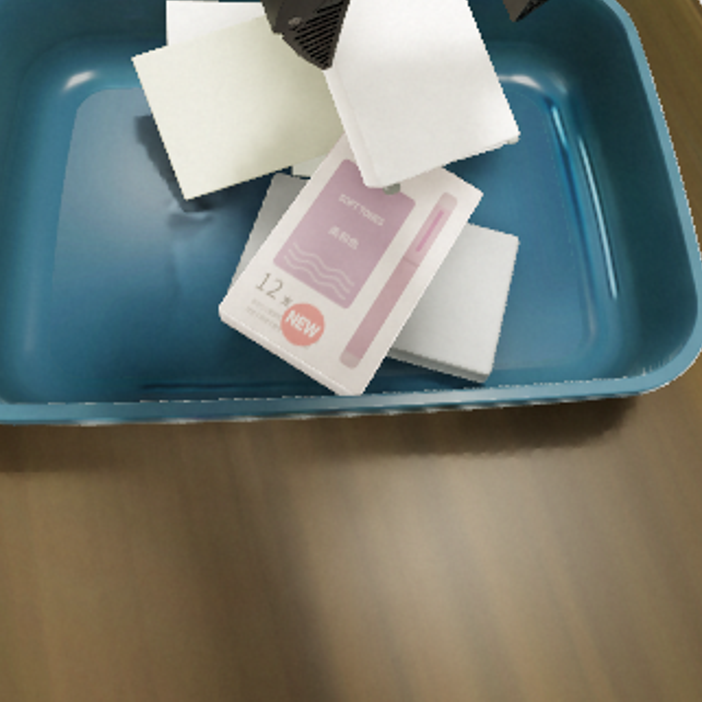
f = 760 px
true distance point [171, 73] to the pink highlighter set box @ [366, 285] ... 0.149 m
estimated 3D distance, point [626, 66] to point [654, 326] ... 0.143 m
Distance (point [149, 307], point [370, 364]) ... 0.123 m
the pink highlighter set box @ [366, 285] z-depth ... 0.351 m
